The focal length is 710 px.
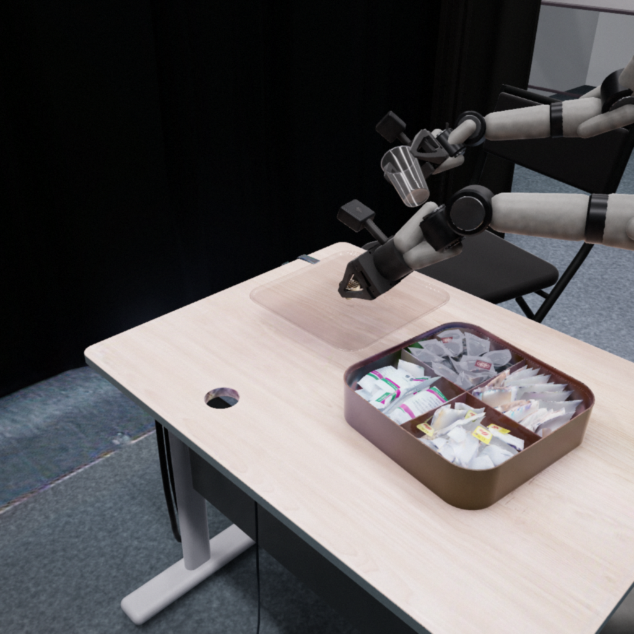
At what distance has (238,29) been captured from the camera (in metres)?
2.232

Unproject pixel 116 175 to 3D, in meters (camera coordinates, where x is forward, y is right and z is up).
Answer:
(1.943, -0.548, 0.387)

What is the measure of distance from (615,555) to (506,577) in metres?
0.130

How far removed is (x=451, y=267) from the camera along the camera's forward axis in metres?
1.753

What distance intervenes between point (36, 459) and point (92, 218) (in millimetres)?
654

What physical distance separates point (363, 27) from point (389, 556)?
6.501ft

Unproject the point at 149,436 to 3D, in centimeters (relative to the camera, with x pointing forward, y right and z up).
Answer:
(187.2, -44.2, -31.4)

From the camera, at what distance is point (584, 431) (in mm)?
919

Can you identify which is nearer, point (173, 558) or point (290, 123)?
point (173, 558)

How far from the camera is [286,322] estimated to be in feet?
3.901

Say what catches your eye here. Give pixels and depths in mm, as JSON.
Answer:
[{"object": "white tea bag", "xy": [496, 430], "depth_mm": 888}, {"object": "clear cup", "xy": [408, 178], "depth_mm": 1209}]

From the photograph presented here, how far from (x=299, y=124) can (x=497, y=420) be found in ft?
5.686

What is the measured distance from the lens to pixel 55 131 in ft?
5.835

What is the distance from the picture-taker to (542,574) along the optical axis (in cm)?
75.2

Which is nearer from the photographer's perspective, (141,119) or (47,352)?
(141,119)

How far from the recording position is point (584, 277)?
269.2 cm

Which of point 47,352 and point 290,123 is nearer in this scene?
point 47,352

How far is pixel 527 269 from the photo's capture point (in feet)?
5.739
